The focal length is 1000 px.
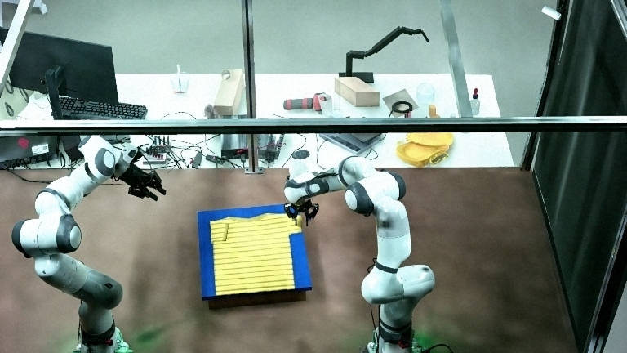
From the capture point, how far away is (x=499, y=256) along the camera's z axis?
156.67 inches

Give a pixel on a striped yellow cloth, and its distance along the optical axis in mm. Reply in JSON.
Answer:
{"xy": [262, 239], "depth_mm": 3906}

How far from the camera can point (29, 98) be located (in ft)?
15.615

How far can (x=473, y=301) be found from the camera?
3804 mm

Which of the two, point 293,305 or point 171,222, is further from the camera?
point 171,222

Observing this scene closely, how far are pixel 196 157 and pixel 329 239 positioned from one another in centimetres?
76.9

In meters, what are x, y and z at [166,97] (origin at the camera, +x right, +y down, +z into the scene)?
(-0.704, -0.376, 4.765)

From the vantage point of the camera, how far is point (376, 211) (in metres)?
3.312

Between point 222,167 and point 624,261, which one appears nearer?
point 624,261

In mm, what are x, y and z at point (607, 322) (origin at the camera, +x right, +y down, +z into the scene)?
(959, 475, 3253)

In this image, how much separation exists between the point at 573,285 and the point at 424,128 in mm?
1296

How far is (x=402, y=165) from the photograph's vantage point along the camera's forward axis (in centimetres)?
440.0

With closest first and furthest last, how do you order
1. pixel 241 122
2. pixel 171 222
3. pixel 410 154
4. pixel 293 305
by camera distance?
pixel 241 122 < pixel 293 305 < pixel 171 222 < pixel 410 154

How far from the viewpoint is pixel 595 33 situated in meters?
3.453

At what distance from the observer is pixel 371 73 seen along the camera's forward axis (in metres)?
4.894

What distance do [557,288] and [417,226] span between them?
0.615 metres

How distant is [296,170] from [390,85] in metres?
1.278

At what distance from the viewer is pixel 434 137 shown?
4.507m

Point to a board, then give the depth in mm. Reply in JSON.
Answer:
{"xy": [295, 249], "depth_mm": 3873}
